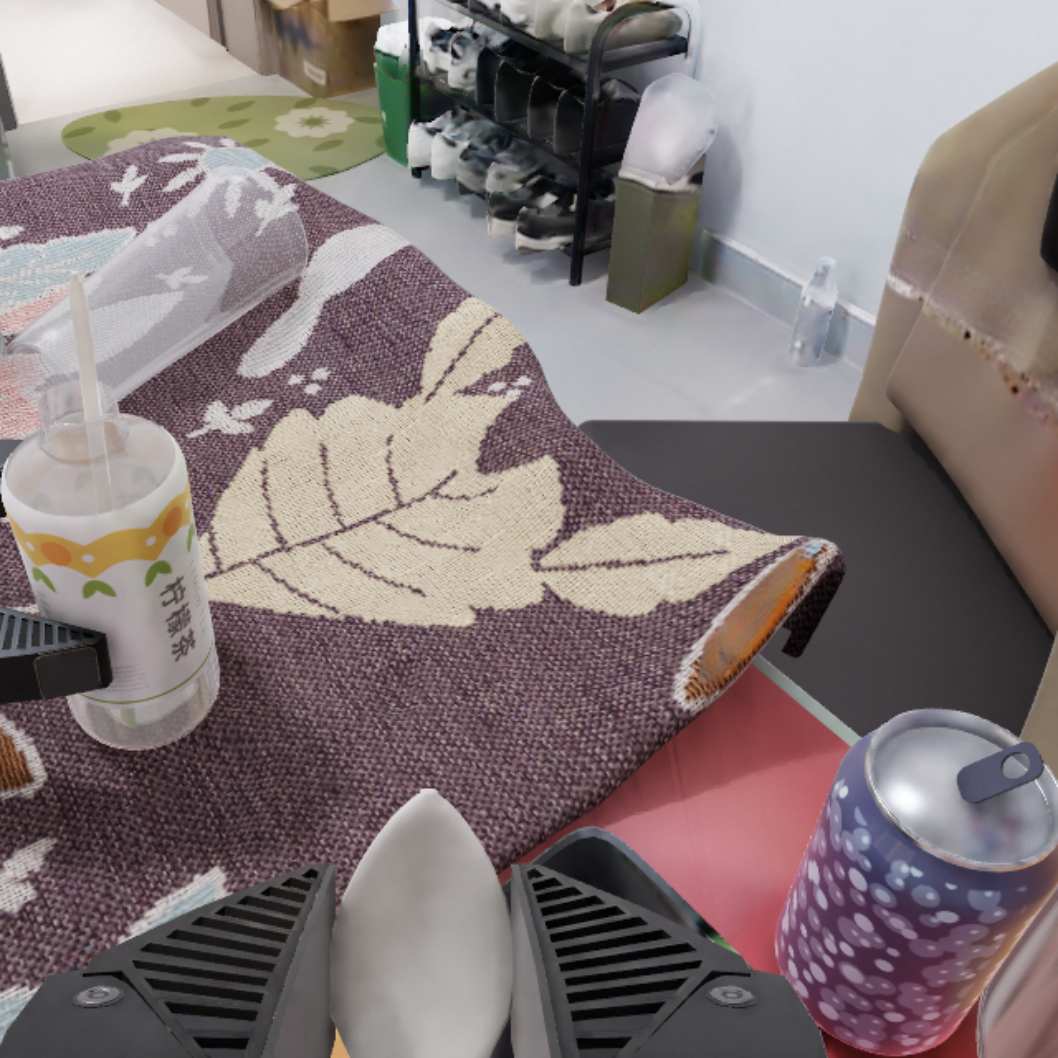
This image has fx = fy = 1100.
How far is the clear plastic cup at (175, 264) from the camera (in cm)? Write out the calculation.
Real span ≈ 7.2 cm
Edges: (149, 226), (221, 330)
Apparent span = √((221 − 149)² + (330 − 226)²) = 126 px
Depth = focal length × real span ÷ apparent span = 1100 × 7.2 ÷ 126 = 62.9 cm
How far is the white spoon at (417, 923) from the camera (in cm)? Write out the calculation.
Real span ≈ 2.7 cm
Edges: (334, 923), (512, 923)
Apparent span = 512 − 334 = 178 px
Depth = focal length × real span ÷ apparent span = 1100 × 2.7 ÷ 178 = 16.7 cm
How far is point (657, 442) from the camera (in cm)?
108.4
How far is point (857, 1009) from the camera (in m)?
0.347
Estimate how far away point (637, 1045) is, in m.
0.112
